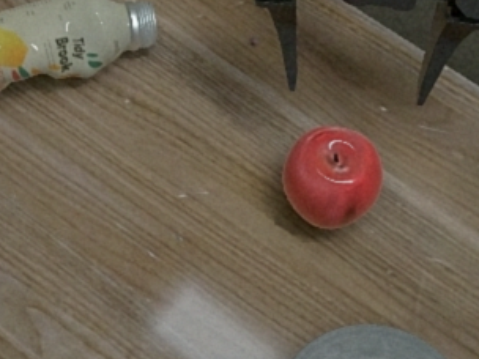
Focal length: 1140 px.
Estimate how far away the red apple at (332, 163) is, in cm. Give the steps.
Physical size ≈ 7.5 cm
Opposite edges: (332, 125), (332, 228)
Size in the image = 228 - 125 = 103 px
Depth = focal length · physical size / size in the image = 1140 · 7.5 / 103 = 83.0 cm
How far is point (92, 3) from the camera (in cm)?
90.2
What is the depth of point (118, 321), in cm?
84.5
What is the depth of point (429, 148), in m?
0.897
